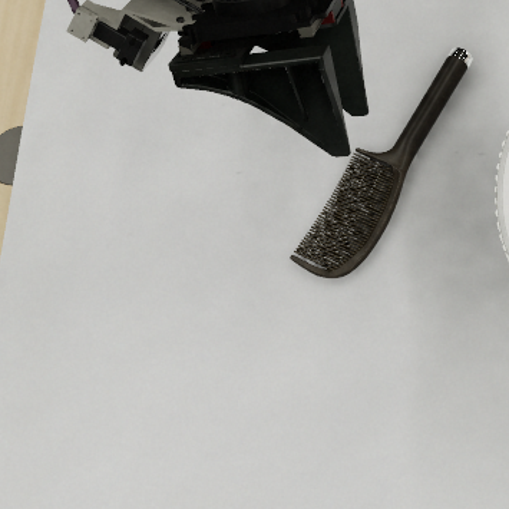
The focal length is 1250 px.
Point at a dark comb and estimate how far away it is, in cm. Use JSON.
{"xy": [393, 162], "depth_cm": 95.6}
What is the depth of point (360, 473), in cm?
85.4
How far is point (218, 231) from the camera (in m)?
0.963
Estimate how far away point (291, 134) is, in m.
0.998
